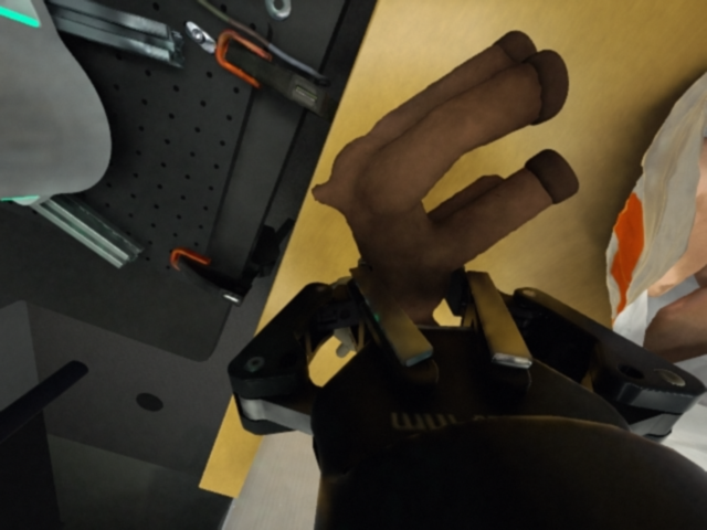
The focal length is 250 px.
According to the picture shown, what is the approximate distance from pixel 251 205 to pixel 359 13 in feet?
3.581

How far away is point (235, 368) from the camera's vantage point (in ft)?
0.247

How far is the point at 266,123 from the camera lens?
0.854ft

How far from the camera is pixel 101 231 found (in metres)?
0.284

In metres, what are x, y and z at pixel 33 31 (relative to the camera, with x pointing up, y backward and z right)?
(0.172, -0.186, -0.235)

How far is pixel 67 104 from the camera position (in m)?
0.200

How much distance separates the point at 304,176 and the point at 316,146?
14.5 centimetres

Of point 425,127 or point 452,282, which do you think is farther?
point 452,282

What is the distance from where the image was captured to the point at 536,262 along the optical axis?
26.0 centimetres

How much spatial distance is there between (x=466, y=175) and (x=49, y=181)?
365mm

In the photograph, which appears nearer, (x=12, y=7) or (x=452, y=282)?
(x=452, y=282)

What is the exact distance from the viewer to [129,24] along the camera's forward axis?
7.89 inches

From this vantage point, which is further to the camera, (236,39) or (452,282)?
(236,39)

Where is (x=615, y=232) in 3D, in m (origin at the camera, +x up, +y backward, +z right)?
(0.027, -0.210, 0.218)

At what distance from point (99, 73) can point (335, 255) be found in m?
0.275

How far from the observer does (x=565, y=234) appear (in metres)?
0.246

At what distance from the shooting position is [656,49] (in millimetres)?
185
